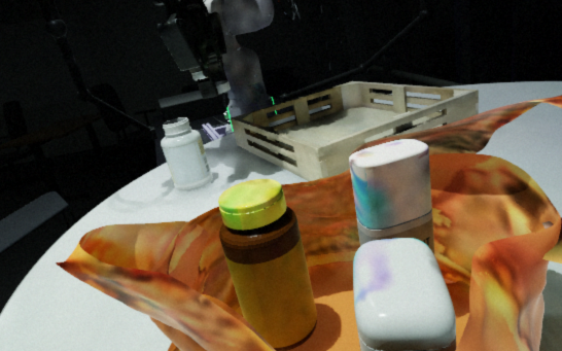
[request] Would the white bottle at (196, 169) be farther from the viewpoint than the spot at pixel (376, 166)?
[reply] yes
[request] Depth check: is the spot at pixel (138, 261) in front of the wooden crate at (303, 137) from the camera's point of view?
[reply] yes
[request] So how far away from us is the spot at pixel (397, 218) in this picture (inches)?
[reply] 8.7
[request] Of the two, the spot at pixel (470, 160) and the spot at pixel (266, 168), which one is farther back?
[reply] spot at pixel (266, 168)
[request] how far between the white bottle at (196, 169) and the spot at pixel (397, 218)
Give it in inches.
[reply] 14.7
[request] If I drew a straight line from the wooden crate at (303, 137) to the spot at pixel (138, 261), how long would it be (inches)?
[reply] 19.6
